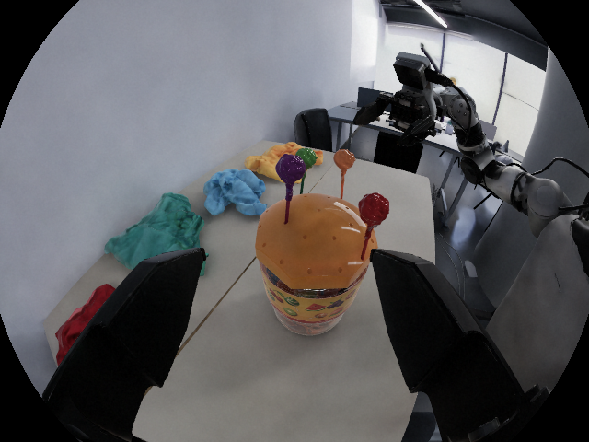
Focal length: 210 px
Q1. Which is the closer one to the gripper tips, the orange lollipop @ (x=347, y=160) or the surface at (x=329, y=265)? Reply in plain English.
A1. Closer one's the surface at (x=329, y=265).

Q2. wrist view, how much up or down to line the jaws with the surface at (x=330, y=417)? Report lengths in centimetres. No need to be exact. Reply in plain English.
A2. The surface at (x=330, y=417) is 32 centimeters down.

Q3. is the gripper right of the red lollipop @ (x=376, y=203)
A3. no

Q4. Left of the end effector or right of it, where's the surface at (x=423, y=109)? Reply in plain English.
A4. It's right for the surface at (x=423, y=109).

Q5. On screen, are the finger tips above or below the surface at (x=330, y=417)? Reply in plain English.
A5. In the photo, the finger tips are above the surface at (x=330, y=417).

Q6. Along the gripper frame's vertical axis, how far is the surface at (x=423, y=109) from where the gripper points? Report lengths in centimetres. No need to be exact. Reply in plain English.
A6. It's 9 centimeters up in the gripper's frame.

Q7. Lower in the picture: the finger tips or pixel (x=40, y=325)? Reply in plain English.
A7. Pixel (x=40, y=325) is lower in the picture.

